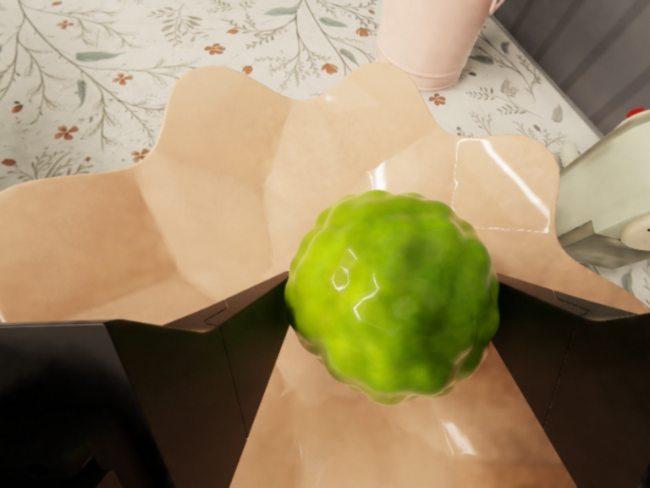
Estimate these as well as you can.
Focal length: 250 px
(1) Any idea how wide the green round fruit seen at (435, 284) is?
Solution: Roughly 2.7 inches
